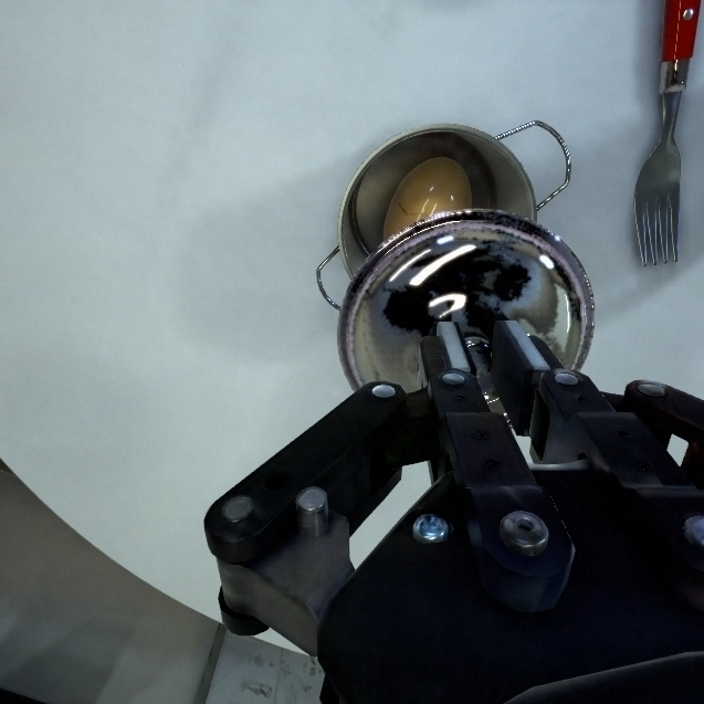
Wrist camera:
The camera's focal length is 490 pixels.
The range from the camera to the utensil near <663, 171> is 28.6 cm.
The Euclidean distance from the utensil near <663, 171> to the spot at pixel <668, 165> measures 0.4 cm.
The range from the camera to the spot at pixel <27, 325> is 34.0 cm.
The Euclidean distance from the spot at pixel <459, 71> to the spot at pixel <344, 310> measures 17.4 cm.
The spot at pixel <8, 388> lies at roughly 36.2 cm from the camera.
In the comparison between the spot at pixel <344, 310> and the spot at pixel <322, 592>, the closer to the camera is the spot at pixel <322, 592>.
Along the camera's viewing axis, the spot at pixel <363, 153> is 28.7 cm out.
